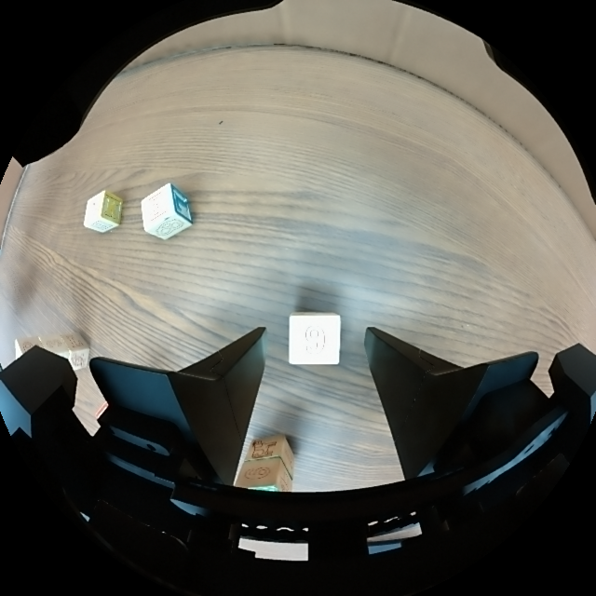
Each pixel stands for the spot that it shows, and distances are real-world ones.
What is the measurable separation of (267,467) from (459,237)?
0.787 ft

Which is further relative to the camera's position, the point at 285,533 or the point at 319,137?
the point at 319,137

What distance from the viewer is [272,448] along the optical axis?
13.8 centimetres

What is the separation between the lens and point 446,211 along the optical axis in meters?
0.155

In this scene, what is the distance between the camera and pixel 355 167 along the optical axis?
158mm

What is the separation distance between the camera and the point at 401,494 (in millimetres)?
22

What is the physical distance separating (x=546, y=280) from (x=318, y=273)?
304 millimetres

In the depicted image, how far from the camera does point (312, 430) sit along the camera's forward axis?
0.514ft

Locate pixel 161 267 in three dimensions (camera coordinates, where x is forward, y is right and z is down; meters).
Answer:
(0.161, -0.116, -0.026)

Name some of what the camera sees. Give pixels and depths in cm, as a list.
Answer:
- white block (316, 343): 12.7 cm

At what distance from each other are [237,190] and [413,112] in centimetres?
21.4

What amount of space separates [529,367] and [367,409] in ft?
0.463

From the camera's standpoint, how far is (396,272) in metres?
0.156

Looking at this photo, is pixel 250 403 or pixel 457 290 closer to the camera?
pixel 250 403

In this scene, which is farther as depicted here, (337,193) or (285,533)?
(337,193)

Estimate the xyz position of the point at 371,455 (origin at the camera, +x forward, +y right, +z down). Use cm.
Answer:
(15.5, 6.6, 14.2)

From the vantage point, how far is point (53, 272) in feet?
0.549

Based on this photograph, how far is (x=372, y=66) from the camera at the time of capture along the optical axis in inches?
6.25
